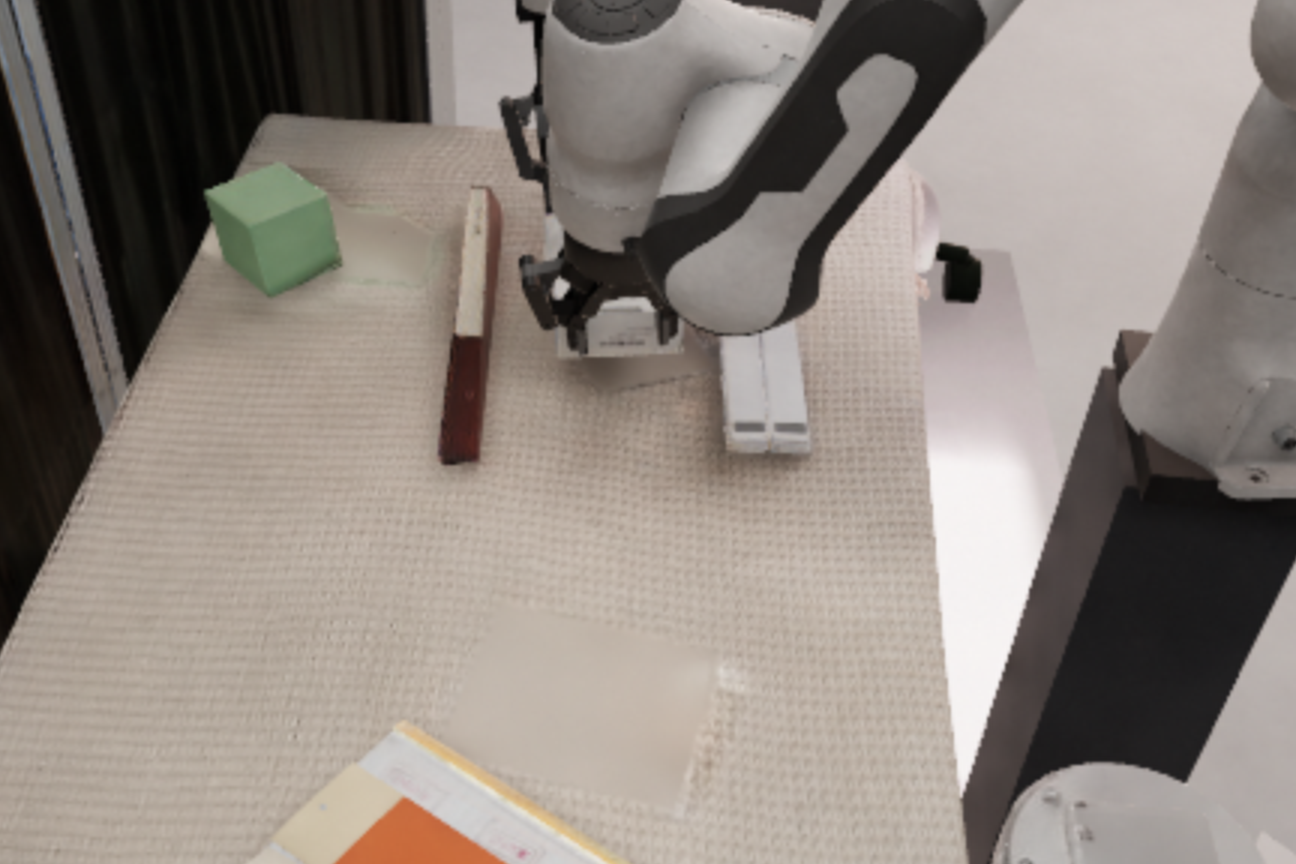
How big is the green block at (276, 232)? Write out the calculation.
True size ≈ 9.5 cm
Opposite edges: (253, 171), (297, 284)
Size in the image = √((297 − 253)² + (284 − 171)²) = 121 px
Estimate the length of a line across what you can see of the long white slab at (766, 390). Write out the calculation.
True size ≈ 6.1 cm
Opposite edges: (723, 395), (803, 386)
Size in the image = √((803 − 723)² + (395 − 386)²) = 81 px
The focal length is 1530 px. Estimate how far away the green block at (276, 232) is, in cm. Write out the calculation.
Distance from the camera = focal length × true size / size in the image = 1530 × 9.5 / 121 = 120.1 cm
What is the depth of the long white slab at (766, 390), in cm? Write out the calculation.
Distance from the camera = focal length × true size / size in the image = 1530 × 6.1 / 81 = 115.2 cm
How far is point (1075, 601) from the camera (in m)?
1.21
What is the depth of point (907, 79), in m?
0.67
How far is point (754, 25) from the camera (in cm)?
81.4
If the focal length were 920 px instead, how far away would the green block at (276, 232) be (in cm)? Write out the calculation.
Distance from the camera = focal length × true size / size in the image = 920 × 9.5 / 121 = 72.2 cm
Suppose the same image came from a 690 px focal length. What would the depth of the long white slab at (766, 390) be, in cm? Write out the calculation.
Distance from the camera = focal length × true size / size in the image = 690 × 6.1 / 81 = 52.0 cm
